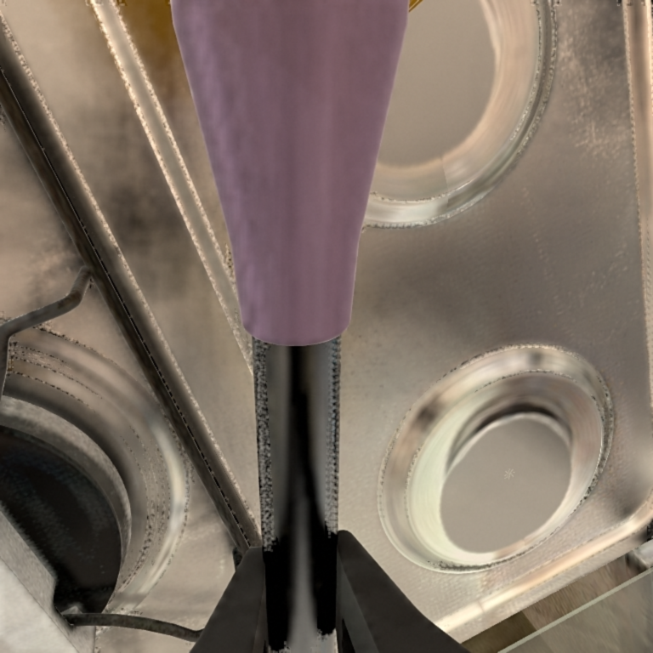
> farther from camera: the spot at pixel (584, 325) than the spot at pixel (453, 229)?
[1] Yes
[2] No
1
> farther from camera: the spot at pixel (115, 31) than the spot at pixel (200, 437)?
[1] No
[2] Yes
1
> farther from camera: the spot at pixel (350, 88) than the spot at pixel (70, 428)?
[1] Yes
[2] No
2
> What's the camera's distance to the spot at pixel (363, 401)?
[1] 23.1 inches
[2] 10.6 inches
2
